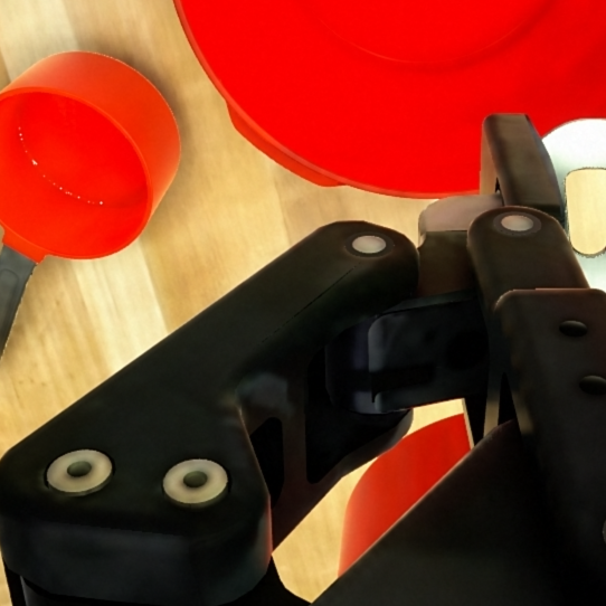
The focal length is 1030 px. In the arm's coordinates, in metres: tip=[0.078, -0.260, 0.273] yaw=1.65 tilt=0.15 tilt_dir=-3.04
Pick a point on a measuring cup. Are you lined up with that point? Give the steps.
Measuring cup: at (85, 171)
Going straight down, the gripper lands at: (490, 20)
Offset right in the picture ≈ -0.138 m
Offset up in the picture ≈ -0.053 m
Picture right, in the arm's axes = (cos(yaw), sin(yaw)) = (cos(1.65), sin(1.65)) = (-0.079, 0.997)
Picture up, in the arm's axes = (-sin(yaw), cos(yaw)) = (-0.997, -0.079)
Move = offset right × picture right + offset up × picture up = -0.138 × (-0.079, 0.997) + (-0.053) × (-0.997, -0.079) = (0.064, -0.133) m
Goal = tip + move = (0.078, -0.260) + (0.064, -0.133) = (0.142, -0.393) m
Distance to move = √(0.064² + (-0.133)²) = 0.148 m
Lined up (within 0.02 m)? 0.148 ≥ 0.02, so no
